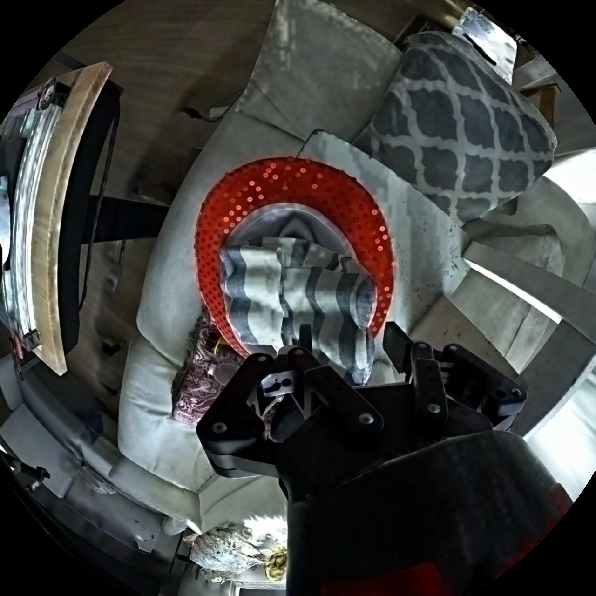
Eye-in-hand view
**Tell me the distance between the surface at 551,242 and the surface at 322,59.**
approximately 20 inches

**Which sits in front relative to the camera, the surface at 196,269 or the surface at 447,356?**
the surface at 447,356

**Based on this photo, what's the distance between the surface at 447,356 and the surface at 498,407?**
approximately 2 inches

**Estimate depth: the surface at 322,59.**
approximately 11 inches

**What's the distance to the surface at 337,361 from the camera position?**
approximately 6 inches

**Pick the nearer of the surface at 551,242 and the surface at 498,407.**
the surface at 498,407

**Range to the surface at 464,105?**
approximately 9 inches

